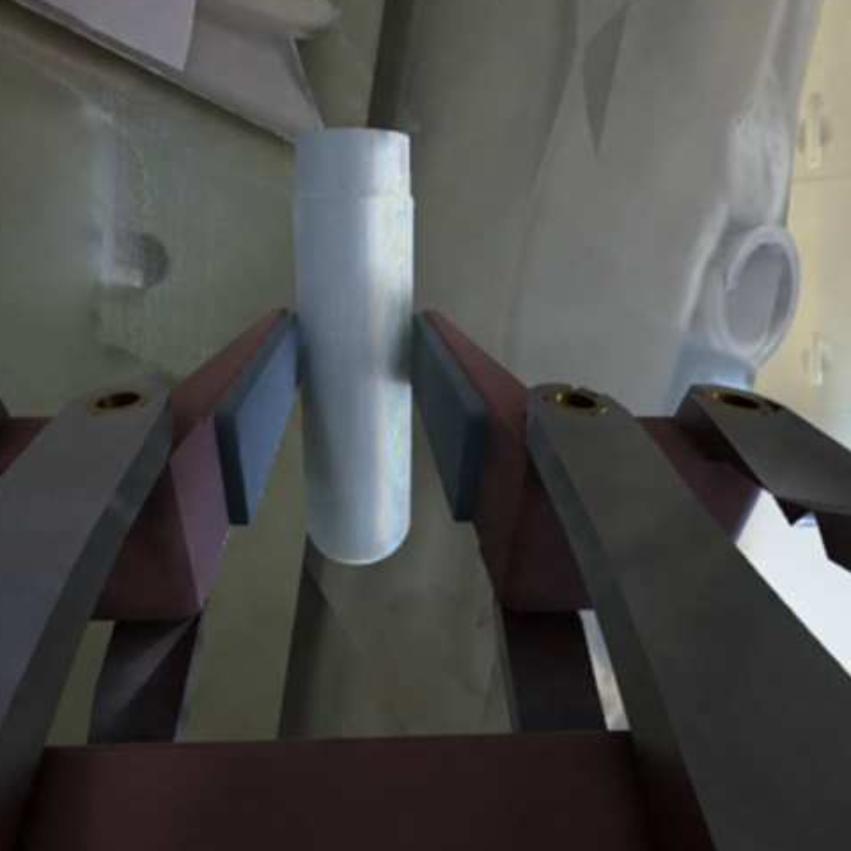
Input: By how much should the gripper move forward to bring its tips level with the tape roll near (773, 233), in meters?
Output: Approx. 0.04 meters.
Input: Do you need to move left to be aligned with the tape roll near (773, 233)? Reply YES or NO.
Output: NO.
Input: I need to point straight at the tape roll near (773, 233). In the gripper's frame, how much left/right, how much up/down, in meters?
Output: Right by 0.15 meters, up by 0.03 meters.
